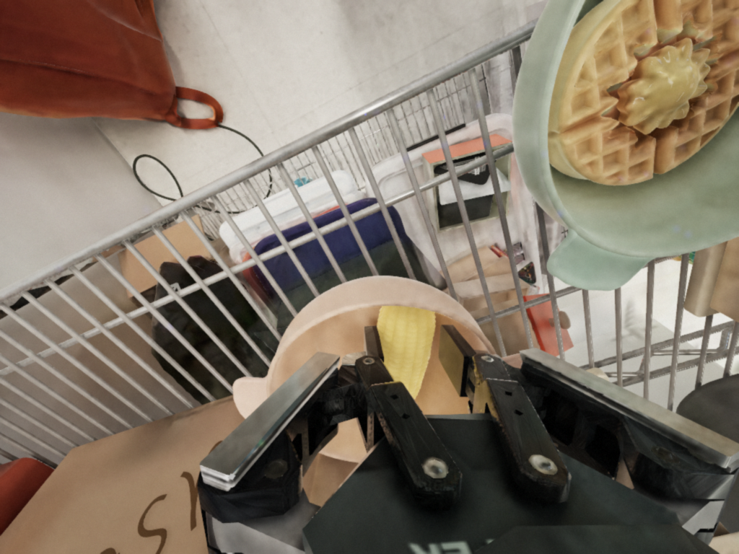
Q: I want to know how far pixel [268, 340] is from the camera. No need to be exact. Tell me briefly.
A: Pixel [268, 340] sits about 0.62 m away.
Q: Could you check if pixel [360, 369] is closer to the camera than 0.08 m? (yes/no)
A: no
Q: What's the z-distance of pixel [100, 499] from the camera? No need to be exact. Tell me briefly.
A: Estimated at 0.19 m.
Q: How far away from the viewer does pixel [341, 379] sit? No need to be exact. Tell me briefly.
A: Around 0.12 m.
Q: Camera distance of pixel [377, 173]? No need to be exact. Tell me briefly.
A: Close to 0.54 m.
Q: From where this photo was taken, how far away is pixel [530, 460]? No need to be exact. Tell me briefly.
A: 0.07 m.
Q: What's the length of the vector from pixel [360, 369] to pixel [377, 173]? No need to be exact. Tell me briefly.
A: The distance is about 0.48 m.
